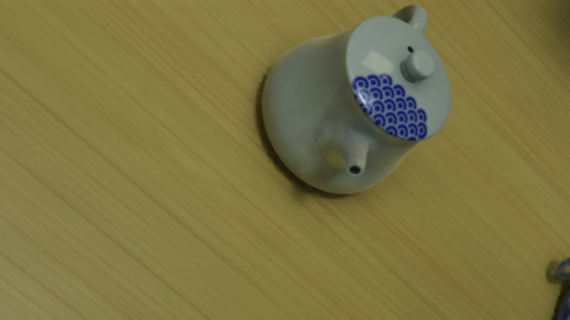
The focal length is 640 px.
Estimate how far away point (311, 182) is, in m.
0.33
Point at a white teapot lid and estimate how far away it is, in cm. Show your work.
Location: (408, 86)
Opposite edges: (367, 18), (427, 138)
Size in pixels = sqrt((427 - 367)^2 + (138 - 18)^2) = 134 px
Actual size: about 6.3 cm
Distance = focal length * actual size / size in pixels = 640 * 6.3 / 134 = 30.1 cm
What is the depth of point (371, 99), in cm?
28.4
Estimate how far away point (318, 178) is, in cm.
32.1
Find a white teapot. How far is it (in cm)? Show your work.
Location: (313, 78)
Opposite edges: (290, 49), (371, 186)
Size in pixels = sqrt((371 - 290)^2 + (186 - 49)^2) = 159 px
Actual size: about 8.1 cm
Distance = focal length * actual size / size in pixels = 640 * 8.1 / 159 = 32.6 cm
